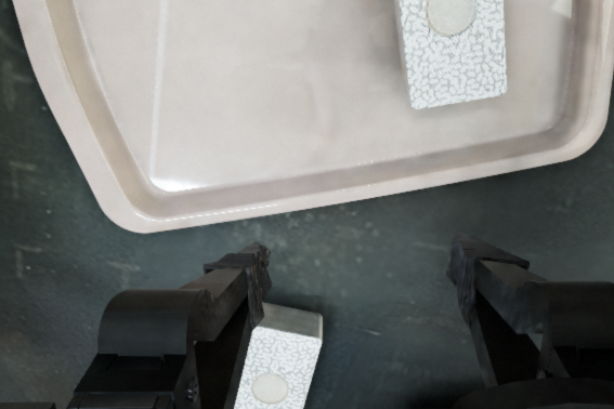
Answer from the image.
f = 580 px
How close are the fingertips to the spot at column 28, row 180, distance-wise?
It measures 15.9 centimetres.
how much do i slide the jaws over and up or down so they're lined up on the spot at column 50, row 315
Shift 15.0 centimetres to the left and 6.4 centimetres down.
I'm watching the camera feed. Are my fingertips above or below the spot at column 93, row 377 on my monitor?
The fingertips appear above the spot at column 93, row 377 in the image.
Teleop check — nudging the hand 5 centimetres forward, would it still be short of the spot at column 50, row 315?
yes
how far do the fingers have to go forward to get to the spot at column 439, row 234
I'd say 6.9 centimetres.
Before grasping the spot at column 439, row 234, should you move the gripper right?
yes
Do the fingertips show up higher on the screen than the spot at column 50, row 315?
Yes.
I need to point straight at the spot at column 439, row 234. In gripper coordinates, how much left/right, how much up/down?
To center the spot at column 439, row 234 on the tool axis, the gripper moves 4.0 centimetres to the right and 1.9 centimetres down.
